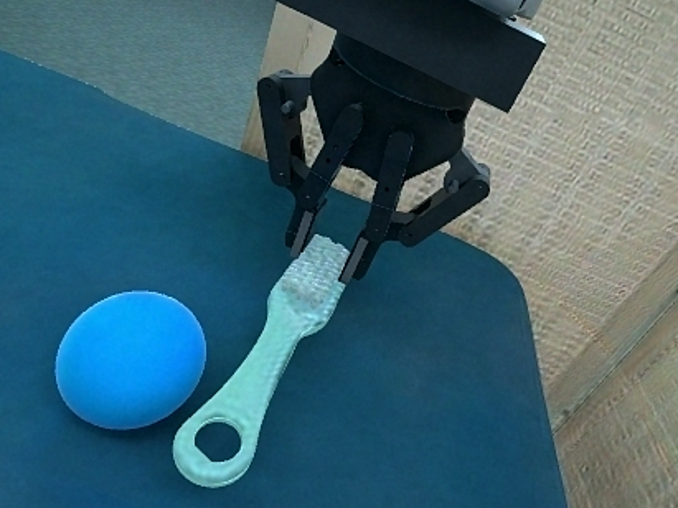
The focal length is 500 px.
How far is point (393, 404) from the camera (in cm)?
31.0
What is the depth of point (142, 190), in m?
0.39
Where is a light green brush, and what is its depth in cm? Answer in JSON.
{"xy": [253, 388], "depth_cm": 22.1}
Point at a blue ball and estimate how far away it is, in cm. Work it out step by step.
Pixel: (142, 342)
Edge pixels: (131, 291), (131, 428)
Size in the image = 428 - 291 = 137 px
Actual size: about 5.9 cm
Distance from the camera = focal length * actual size / size in the image = 500 * 5.9 / 137 = 21.5 cm
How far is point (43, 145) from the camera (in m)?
0.38
